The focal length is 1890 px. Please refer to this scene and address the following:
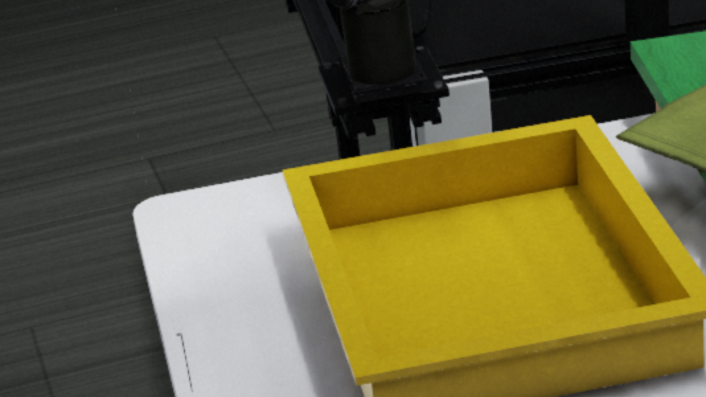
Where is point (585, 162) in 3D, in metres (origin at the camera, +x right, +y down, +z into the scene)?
(0.219, -0.034, 1.787)

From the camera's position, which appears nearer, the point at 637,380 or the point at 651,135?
the point at 637,380

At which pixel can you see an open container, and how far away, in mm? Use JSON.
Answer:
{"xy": [467, 297], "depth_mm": 1672}

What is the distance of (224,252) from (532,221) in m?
0.292

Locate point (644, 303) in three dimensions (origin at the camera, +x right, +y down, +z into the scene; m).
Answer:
(0.252, 0.091, 1.635)

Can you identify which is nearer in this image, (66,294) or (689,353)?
(689,353)

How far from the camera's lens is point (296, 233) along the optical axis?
1810 mm

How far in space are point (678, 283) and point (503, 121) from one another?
0.619 meters

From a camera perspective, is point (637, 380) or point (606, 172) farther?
point (606, 172)

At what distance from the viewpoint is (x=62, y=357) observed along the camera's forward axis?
3033mm

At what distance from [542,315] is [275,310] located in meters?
0.240

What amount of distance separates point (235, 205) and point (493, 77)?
0.395 m

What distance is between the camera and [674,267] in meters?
1.566

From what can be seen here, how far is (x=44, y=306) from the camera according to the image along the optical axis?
3178 mm

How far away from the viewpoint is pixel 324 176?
1772 mm

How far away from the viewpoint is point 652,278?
1628 millimetres

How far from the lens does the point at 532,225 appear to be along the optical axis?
177.0 centimetres

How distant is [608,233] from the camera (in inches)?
68.65
